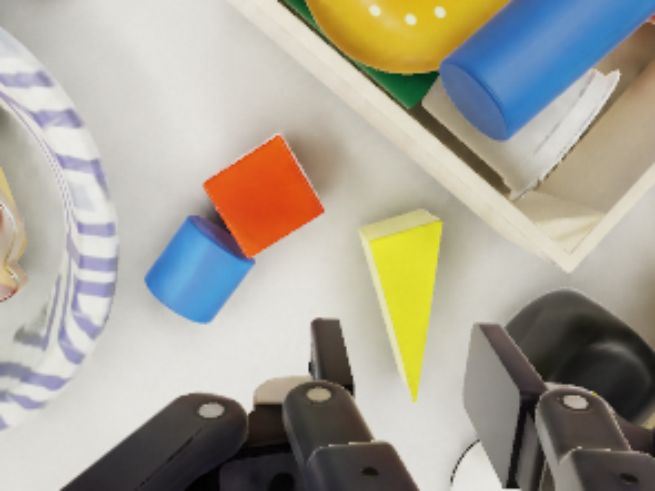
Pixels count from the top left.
Operator: What's the z-distance of the yellow block at (389, 249) from the camera? Roughly is fine. Use a full sentence.
Robot: The z-distance from the camera to the yellow block at (389, 249) is 23 centimetres.
Operator: Let me check the distance from the yellow block at (389, 249) to the red cube at (283, 192). Roughly is fine. Use a full sentence.
Robot: The distance from the yellow block at (389, 249) to the red cube at (283, 192) is 4 centimetres.
Operator: I need to know: is the surface at (140, 341) nearer the camera than the red cube at (283, 192) is? Return a boolean.
Robot: False
Operator: The surface at (67, 7) is further than the surface at (311, 438) by how much? Roughly is fine. Use a full sentence.
Robot: The front-to-back separation from the surface at (311, 438) back to the surface at (67, 7) is 14 centimetres.
